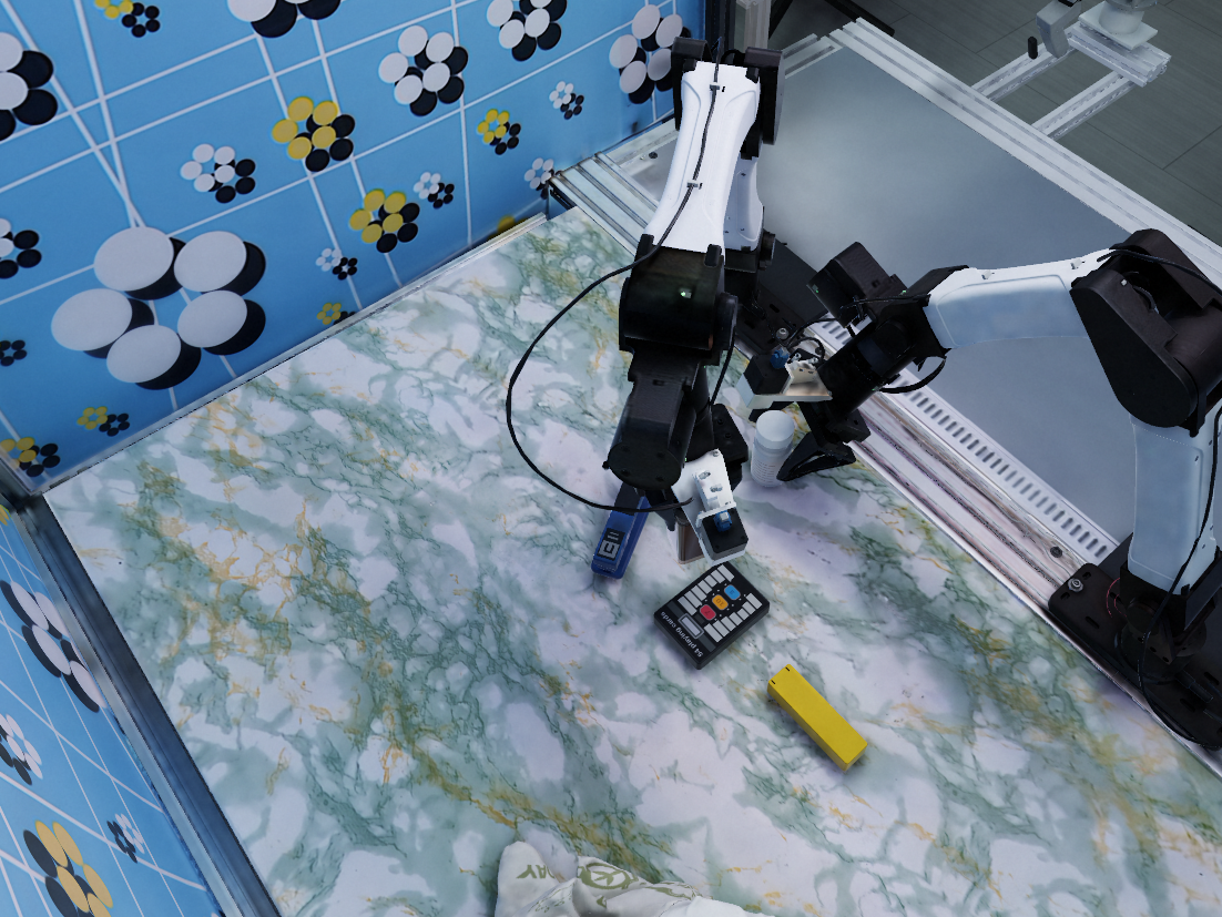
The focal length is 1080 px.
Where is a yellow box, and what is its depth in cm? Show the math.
Location: (816, 713)
Endpoints: (775, 674), (857, 759)
Span in the image = sqrt((857 - 775)**2 + (759 - 674)**2) = 118 px
True span ~ 10.6 cm
Distance = focal length * true span / span in the image = 1080 * 10.6 / 118 = 97.0 cm
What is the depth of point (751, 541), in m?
1.135
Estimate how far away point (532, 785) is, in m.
0.976
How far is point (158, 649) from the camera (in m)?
1.044
